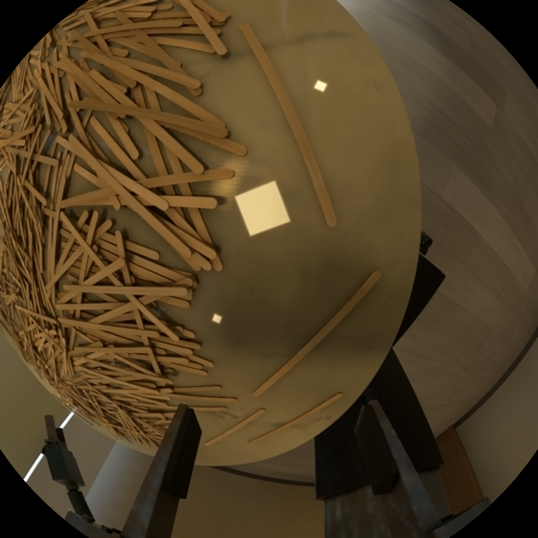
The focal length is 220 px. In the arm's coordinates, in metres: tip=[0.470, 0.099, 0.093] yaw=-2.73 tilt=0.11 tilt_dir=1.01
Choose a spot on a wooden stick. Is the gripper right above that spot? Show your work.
Wooden stick: pixel (289, 364)
Where the gripper would land: (284, 347)
Gap right in the image ≈ 0.004 m
Gap up in the image ≈ -0.014 m
Image right, in the arm's axes = (cos(yaw), sin(yaw)) = (cos(-2.73), sin(-2.73)) = (-0.916, -0.400)
Image up, in the arm's axes = (-sin(yaw), cos(yaw)) = (0.400, -0.916)
Move = gap right × image right + gap up × image up = 0.004 × (-0.916, -0.400) + (-0.014) × (0.400, -0.916) = (-0.009, 0.011) m
Target = tip + move = (0.470, 0.099) + (-0.009, 0.011) = (0.461, 0.110) m
Length of the move = √((-0.009)² + 0.011²) = 0.014 m
Lined up (within 0.02 m)? 0.014 < 0.02, so yes
